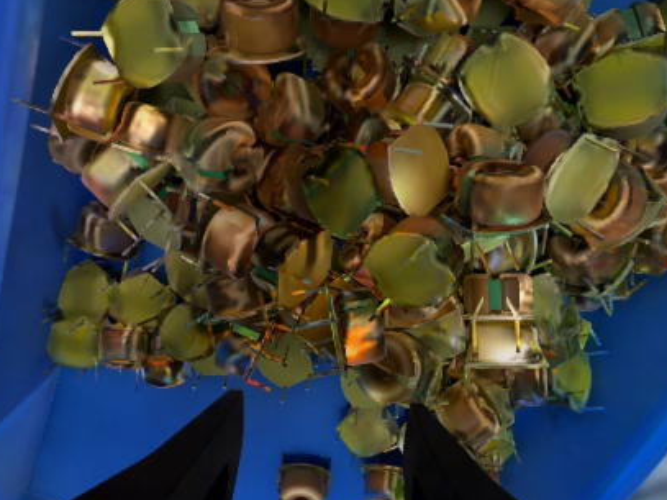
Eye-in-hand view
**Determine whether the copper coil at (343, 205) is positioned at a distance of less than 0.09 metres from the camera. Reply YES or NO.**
NO.

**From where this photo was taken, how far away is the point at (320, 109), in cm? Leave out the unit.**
19.2

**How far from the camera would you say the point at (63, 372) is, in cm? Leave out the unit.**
30.5

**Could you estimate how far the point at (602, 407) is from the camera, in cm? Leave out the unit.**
23.1

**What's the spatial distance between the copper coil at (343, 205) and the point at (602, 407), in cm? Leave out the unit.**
15.3

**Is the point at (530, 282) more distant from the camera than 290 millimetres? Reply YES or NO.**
NO.

